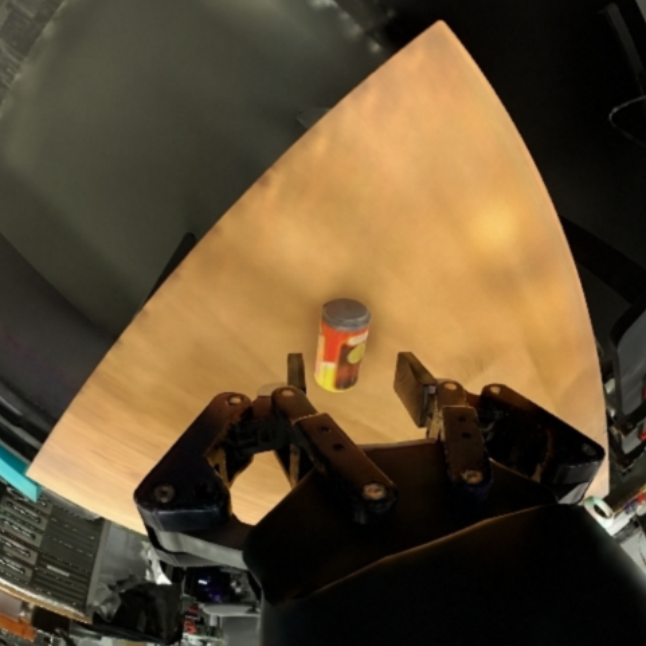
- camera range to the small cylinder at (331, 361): 19.1 centimetres
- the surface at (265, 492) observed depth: 32.2 centimetres
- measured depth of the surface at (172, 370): 21.5 centimetres
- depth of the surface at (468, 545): 3.8 centimetres
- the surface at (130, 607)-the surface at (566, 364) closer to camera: the surface at (566, 364)
